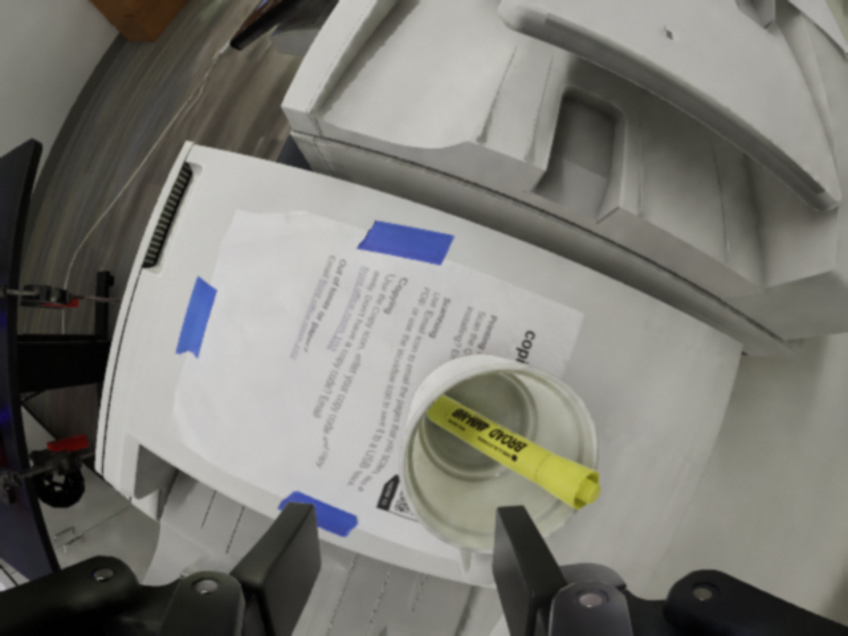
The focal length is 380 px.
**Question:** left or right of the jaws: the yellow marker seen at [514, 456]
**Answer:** right

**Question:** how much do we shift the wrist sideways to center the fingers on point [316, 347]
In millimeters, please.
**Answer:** left by 73 millimeters

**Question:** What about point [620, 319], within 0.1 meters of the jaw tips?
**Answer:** no

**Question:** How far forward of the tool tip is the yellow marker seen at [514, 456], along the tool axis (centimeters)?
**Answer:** ~7.6 centimeters

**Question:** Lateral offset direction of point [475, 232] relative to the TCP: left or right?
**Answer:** right

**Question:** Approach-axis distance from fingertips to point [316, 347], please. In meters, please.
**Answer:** ~0.174 meters

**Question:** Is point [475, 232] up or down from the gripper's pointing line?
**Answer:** up

